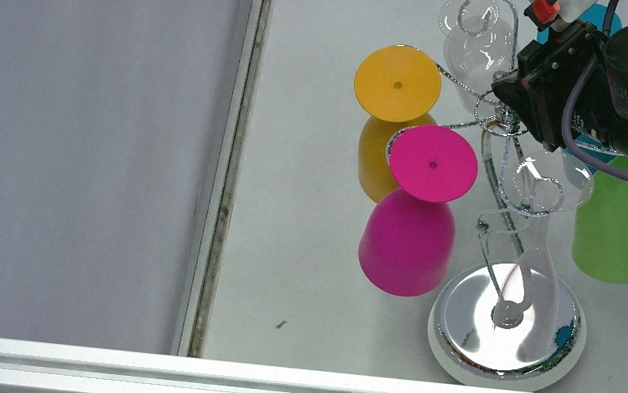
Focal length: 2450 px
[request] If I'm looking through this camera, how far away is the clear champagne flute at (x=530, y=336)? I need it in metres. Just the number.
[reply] 2.17
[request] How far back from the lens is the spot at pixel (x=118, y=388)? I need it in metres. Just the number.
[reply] 1.33
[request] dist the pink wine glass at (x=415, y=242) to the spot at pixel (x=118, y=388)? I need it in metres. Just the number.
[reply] 0.84
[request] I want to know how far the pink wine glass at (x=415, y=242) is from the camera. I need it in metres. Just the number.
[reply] 2.14
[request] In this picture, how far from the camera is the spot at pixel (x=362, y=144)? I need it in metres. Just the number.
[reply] 2.23
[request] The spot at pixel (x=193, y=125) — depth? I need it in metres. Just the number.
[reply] 2.46
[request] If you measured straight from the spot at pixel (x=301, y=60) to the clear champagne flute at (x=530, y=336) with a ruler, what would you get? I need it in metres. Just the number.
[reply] 0.57
